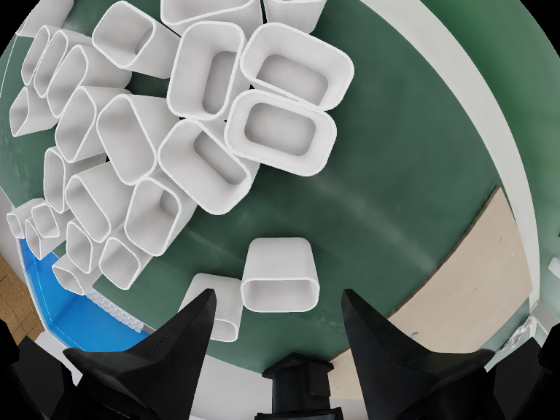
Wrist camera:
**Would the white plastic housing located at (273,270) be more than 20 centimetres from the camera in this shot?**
No.

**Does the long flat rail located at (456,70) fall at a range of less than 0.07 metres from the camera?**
No.

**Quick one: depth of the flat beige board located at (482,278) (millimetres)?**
167 millimetres.

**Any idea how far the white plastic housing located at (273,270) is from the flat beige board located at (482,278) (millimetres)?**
246 millimetres.

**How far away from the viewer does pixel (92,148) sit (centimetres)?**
9.1 centimetres.

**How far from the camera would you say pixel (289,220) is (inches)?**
5.6 inches.

